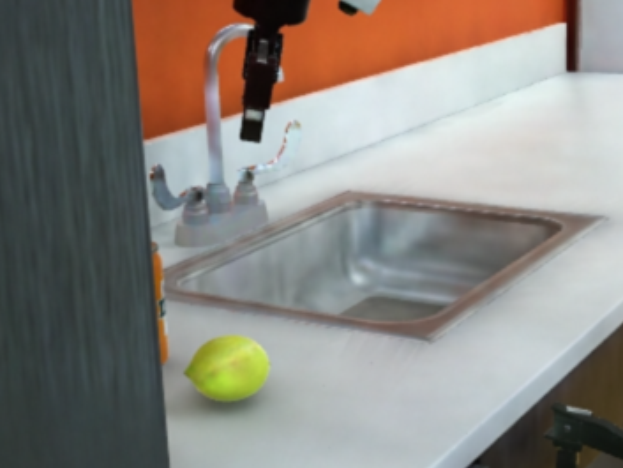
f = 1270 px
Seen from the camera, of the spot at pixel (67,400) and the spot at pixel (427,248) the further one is the spot at pixel (427,248).
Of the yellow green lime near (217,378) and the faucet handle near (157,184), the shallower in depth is the yellow green lime.
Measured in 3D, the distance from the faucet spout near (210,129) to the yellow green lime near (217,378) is 1.8 feet.
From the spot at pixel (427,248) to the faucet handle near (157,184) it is 1.3 feet.
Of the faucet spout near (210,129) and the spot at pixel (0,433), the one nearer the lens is the spot at pixel (0,433).
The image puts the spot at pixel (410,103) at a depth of 6.9 feet.
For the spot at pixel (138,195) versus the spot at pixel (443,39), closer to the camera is the spot at pixel (138,195).
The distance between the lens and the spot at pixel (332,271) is 5.3 feet.
